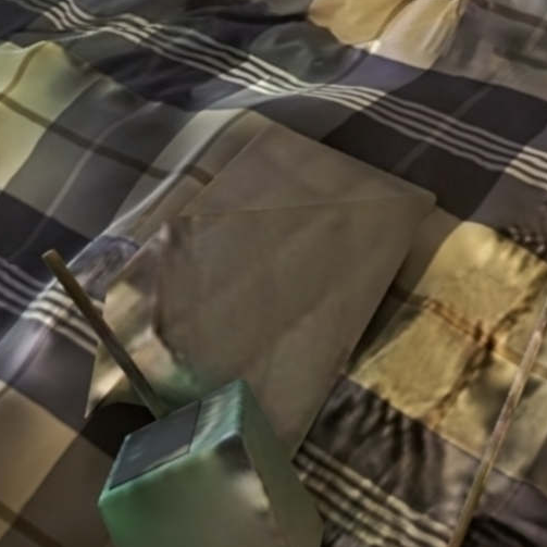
The point at 102,533 is at a depth of 803 millimetres.
Straight-line distance, the stick at 74,295 to the point at 97,102: 397 millimetres.
Relative to the camera, the green container at 249,536 sits at a depth of 655 millimetres.
In camera coordinates, the stick at 74,295 has a depth of 711 millimetres.
